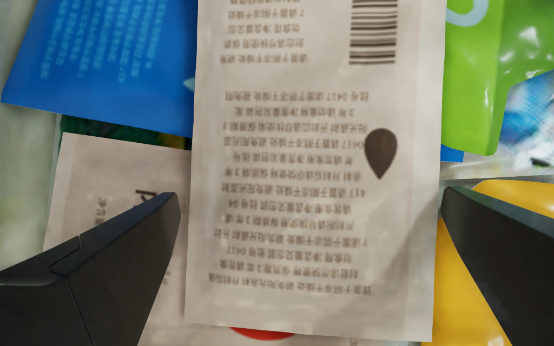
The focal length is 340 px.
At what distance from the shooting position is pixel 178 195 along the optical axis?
0.125 m

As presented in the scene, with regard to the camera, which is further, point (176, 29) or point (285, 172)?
point (176, 29)

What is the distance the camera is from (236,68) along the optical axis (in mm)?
115

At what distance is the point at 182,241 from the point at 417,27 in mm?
109

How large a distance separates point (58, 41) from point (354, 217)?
135mm

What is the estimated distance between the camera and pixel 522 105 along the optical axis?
120 millimetres

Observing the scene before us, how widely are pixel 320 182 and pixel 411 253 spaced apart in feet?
0.121

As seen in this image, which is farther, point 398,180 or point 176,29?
point 176,29

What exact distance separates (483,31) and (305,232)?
9.4cm

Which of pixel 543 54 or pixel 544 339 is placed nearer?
pixel 544 339

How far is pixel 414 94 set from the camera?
108mm

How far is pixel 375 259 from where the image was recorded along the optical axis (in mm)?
107

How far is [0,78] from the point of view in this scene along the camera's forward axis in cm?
13.5

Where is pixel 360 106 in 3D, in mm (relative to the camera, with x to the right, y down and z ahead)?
(27, -22, 108)

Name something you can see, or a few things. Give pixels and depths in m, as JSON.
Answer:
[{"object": "pale pink packet", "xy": [345, 194], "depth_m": 0.108}]

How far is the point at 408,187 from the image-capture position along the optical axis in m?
0.107

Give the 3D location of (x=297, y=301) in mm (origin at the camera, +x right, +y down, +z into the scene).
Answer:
(7, 43, 112)

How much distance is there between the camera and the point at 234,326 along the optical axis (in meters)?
0.117
